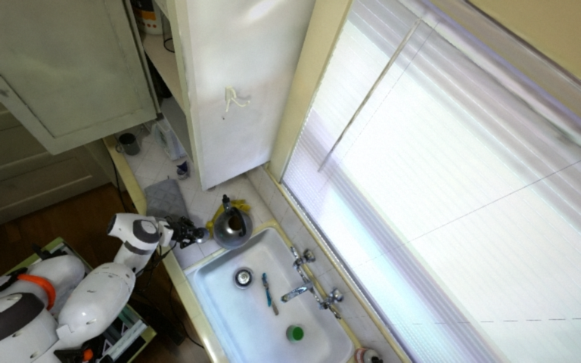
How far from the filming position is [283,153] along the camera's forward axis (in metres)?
1.042

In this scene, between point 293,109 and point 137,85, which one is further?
point 137,85

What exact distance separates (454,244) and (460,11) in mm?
455

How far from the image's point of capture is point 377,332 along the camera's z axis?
3.314 ft

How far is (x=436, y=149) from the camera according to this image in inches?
20.52

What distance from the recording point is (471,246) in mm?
549

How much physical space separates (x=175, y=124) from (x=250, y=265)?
823 millimetres

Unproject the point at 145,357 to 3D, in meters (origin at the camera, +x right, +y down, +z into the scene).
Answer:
(-0.949, 1.152, 1.689)

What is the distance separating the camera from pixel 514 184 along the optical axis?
1.432 ft

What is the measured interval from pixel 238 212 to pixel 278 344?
0.701 m

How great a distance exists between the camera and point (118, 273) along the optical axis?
61.3 centimetres

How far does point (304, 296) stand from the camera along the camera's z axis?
53.88 inches

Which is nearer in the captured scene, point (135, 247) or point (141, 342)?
point (135, 247)

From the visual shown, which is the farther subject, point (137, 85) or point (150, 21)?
point (137, 85)

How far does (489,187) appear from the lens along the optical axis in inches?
18.52

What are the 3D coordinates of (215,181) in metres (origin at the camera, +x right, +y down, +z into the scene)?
(-0.293, -0.001, 1.013)

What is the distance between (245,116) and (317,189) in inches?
14.40

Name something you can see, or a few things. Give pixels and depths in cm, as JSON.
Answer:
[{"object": "orange soap bottle", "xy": [368, 355], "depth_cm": 105.8}, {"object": "faucet spout", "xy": [294, 292], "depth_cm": 104.8}, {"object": "mug", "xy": [135, 149], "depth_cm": 136.2}, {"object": "kettle", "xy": [238, 228], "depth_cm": 132.1}]
